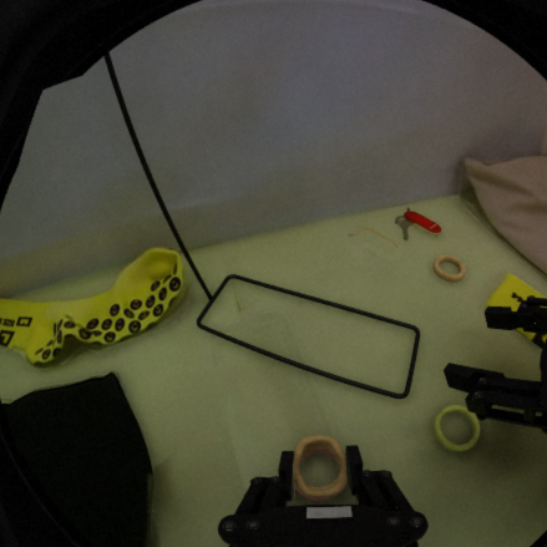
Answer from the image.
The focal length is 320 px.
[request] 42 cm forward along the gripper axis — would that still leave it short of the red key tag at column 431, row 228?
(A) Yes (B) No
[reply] (B)
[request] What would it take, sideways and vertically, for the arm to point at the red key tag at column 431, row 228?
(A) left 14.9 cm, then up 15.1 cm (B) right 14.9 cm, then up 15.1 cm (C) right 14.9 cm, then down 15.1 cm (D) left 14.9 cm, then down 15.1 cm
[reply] (B)
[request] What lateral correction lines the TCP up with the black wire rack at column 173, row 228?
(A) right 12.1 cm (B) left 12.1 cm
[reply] (B)
